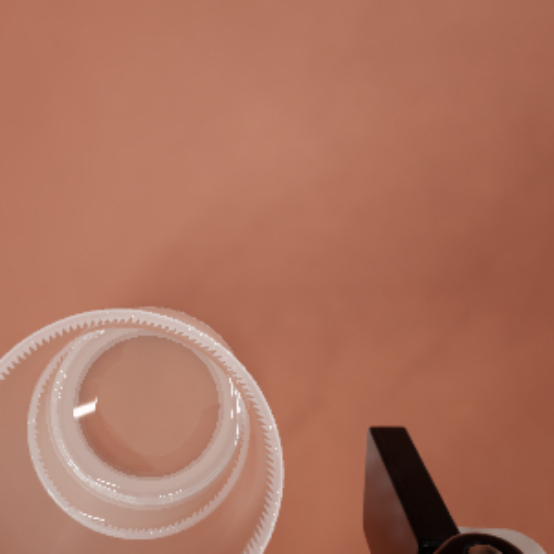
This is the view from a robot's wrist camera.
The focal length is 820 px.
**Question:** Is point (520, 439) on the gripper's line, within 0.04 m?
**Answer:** No

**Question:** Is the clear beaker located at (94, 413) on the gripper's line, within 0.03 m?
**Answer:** Yes

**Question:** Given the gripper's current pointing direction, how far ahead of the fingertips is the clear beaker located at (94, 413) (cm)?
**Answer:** 2.3 cm

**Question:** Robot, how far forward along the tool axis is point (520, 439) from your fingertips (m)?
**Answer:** 0.047 m

